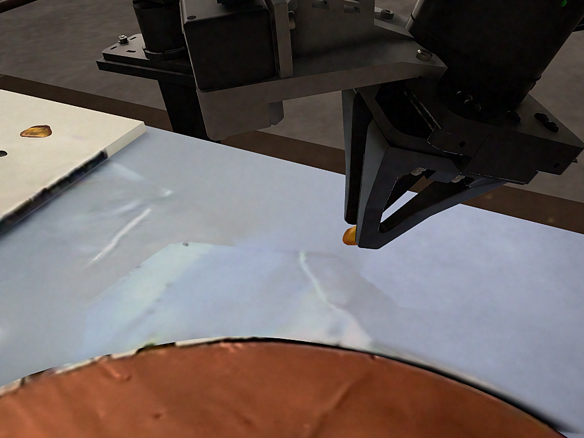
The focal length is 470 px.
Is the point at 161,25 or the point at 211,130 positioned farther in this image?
the point at 161,25

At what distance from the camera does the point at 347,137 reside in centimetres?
22.9

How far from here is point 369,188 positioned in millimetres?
207

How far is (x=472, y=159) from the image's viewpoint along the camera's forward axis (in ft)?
0.535

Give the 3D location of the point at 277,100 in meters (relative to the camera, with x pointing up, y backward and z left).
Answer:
(0.044, -0.172, 0.005)

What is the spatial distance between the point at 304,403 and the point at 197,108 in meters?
0.467

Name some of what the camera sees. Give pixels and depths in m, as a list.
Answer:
- cream-white board [39,158]: 0.442 m
- fallen leaf [36,133]: 0.482 m

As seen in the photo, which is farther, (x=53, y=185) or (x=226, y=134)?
(x=53, y=185)

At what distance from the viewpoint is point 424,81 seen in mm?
165

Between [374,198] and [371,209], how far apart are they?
0.011m

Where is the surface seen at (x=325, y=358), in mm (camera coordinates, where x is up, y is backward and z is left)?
(-75, -251, -18)

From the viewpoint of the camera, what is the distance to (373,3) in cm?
16.7

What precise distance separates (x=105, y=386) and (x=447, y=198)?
0.203 m

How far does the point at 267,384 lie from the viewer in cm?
24.4

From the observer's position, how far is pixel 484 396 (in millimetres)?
226

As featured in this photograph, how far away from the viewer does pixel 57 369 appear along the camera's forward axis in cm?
26.5

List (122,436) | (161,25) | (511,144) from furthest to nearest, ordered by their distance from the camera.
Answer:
1. (161,25)
2. (122,436)
3. (511,144)

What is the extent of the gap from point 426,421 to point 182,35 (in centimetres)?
48.9
